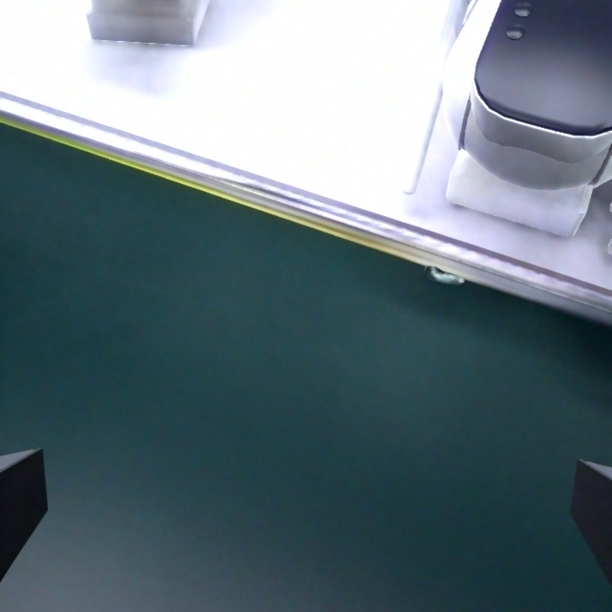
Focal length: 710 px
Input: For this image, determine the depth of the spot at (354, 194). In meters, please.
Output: 0.412 meters
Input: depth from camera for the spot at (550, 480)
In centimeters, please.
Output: 33.2 centimeters
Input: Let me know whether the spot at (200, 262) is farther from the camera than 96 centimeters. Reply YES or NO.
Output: NO
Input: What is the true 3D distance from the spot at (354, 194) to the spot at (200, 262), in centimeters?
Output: 9.8 centimeters
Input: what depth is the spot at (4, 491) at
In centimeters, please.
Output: 10.4 centimeters
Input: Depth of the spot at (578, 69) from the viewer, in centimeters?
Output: 25.1 centimeters
